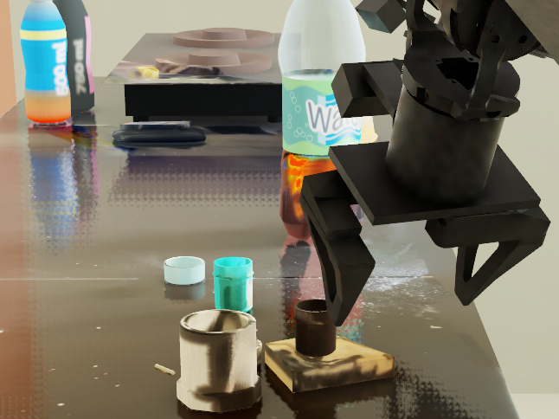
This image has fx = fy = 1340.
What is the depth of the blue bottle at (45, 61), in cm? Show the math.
Real size ≈ 6.1 cm
Edges: (24, 63), (66, 60)
Size in the image = sqrt((66 - 24)^2 + (63 - 60)^2) = 42 px
Distance from the camera = focal length * real size / size in the image = 1340 * 6.1 / 42 = 194.6 cm
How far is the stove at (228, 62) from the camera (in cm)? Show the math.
Real size ≈ 16.6 cm
Edges: (155, 62), (270, 62)
Size in the image = 270 - 155 = 115 px
Distance from the camera = focal length * real size / size in the image = 1340 * 16.6 / 115 = 193.4 cm
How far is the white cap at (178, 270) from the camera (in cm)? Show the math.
Real size ≈ 3.7 cm
Edges: (164, 270), (205, 270)
Size in the image = 205 - 164 = 41 px
Distance from the camera = focal length * real size / size in the image = 1340 * 3.7 / 41 = 120.9 cm
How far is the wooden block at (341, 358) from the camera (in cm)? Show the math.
Real size ≈ 8.4 cm
Edges: (271, 369), (381, 352)
Size in the image = sqrt((381 - 271)^2 + (369 - 352)^2) = 111 px
Distance from the camera = focal length * real size / size in the image = 1340 * 8.4 / 111 = 101.4 cm
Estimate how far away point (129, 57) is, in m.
2.065
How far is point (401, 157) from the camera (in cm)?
71.5
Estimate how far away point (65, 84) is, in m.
1.972
